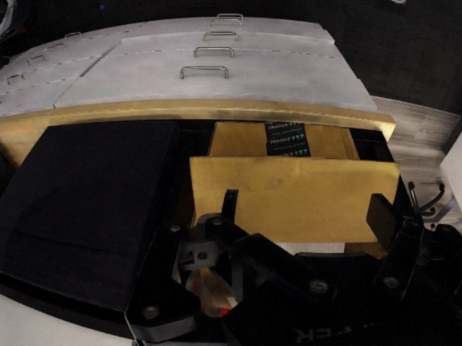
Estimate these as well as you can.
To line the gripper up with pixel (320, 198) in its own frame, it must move 0.040 m down.
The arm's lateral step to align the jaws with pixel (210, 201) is 0.080 m to the left.
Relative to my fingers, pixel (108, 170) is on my left.
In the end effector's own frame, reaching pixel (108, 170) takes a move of 0.259 m to the left, 0.043 m down and 0.174 m forward.
